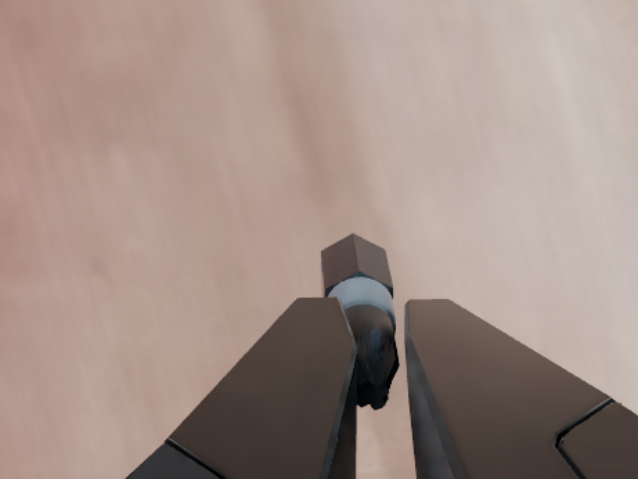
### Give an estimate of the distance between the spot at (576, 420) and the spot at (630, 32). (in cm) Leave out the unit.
15.3

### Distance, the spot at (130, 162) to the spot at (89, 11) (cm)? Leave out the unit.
2.7

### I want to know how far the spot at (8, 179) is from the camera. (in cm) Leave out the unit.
21.8

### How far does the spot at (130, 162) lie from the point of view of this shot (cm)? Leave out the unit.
21.7

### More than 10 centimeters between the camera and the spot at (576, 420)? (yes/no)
no

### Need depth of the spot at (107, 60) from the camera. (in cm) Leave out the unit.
21.8

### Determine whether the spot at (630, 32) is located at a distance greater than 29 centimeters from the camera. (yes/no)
no

